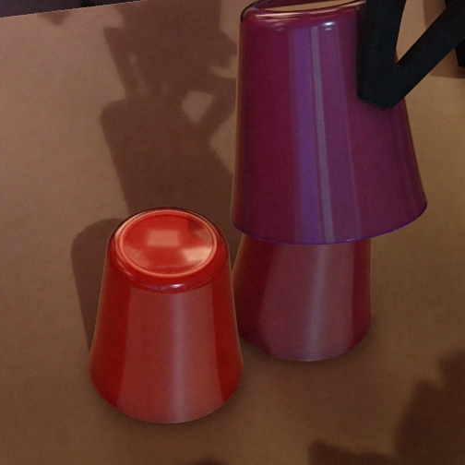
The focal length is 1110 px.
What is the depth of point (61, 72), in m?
0.735
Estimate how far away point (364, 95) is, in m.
0.389
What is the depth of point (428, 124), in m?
0.686
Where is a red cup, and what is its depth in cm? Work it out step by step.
Location: (159, 319)
Edge pixels: (166, 206), (166, 423)
Size in the image = 423 - 206 = 217 px
Actual size ≈ 10.2 cm
Distance = focal length × actual size / size in the image = 1110 × 10.2 / 217 = 52.2 cm
